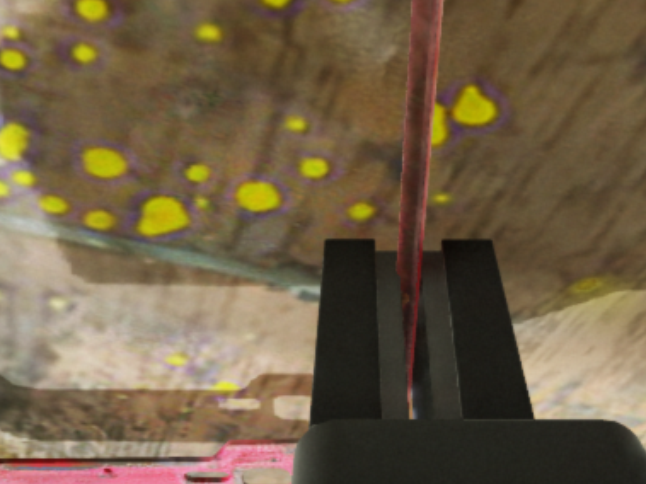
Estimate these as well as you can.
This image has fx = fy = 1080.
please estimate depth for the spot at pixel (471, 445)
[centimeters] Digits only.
6.9
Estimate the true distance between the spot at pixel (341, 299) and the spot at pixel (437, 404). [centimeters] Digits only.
2.0
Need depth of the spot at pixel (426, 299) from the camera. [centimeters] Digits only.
13.3
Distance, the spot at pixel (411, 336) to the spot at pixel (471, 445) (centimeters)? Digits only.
7.6
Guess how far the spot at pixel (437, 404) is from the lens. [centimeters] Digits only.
11.9
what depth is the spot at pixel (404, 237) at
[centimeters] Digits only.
13.1
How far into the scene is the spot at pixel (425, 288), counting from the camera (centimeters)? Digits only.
13.4
